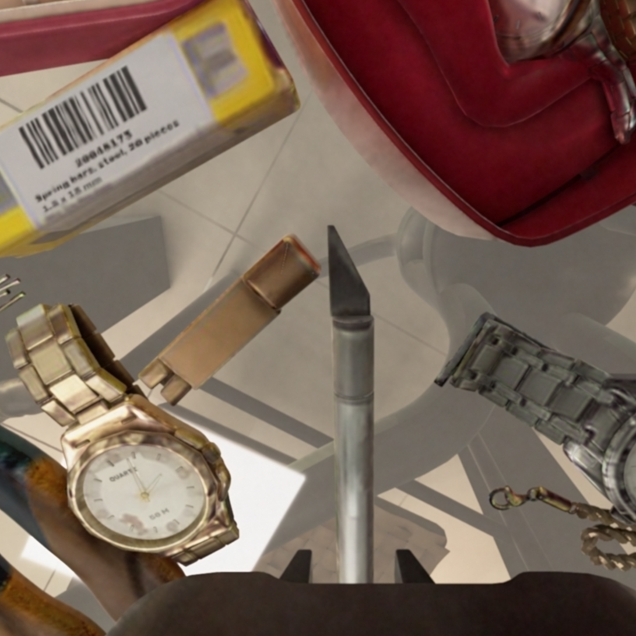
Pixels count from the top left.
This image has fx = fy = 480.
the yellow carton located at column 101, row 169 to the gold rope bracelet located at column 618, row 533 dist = 7.7in
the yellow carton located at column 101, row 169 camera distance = 4.6in
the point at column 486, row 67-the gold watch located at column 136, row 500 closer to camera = the point at column 486, row 67
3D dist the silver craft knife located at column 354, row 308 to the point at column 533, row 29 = 3.2in
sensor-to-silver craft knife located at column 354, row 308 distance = 5.6in
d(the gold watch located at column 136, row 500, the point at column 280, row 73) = 5.0in
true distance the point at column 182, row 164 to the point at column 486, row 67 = 3.0in
